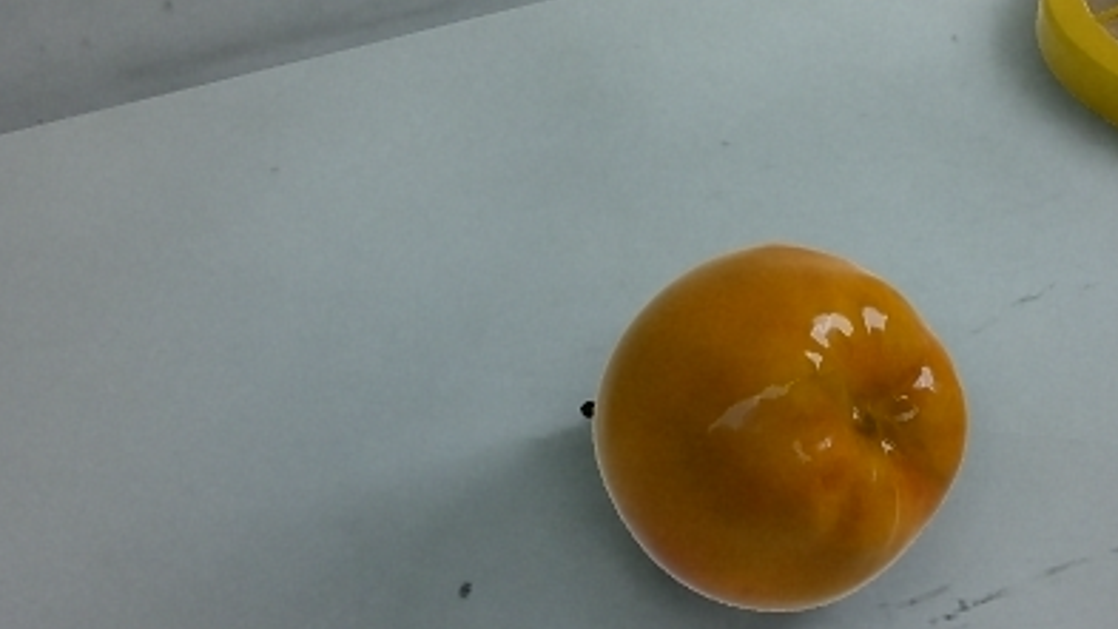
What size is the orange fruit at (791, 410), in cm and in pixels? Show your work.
Physical span: about 7.5 cm
Edges: (648, 555), (904, 298)
Span in pixels = sqrt((904 - 648)^2 + (555 - 298)^2) = 363 px
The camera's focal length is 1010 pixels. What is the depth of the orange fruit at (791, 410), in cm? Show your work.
Distance = focal length * physical span / span in pixels = 1010 * 7.5 / 363 = 20.9 cm
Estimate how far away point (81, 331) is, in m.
0.345
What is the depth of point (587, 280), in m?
0.331
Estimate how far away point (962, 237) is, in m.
0.323
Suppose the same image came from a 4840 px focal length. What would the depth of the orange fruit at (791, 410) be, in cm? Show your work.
Distance = focal length * physical span / span in pixels = 4840 * 7.5 / 363 = 100.0 cm
